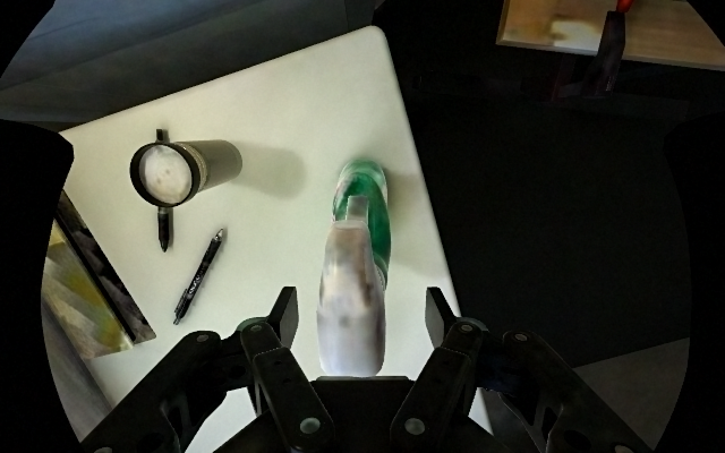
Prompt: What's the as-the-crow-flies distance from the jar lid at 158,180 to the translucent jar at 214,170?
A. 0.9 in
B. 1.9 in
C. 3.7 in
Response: B

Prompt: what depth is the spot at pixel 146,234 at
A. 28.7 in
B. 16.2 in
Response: B

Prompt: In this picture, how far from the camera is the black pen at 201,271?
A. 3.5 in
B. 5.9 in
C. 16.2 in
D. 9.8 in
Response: C

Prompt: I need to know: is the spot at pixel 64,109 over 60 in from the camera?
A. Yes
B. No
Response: B

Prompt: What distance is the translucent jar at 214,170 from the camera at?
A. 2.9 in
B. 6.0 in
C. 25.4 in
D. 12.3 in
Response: D

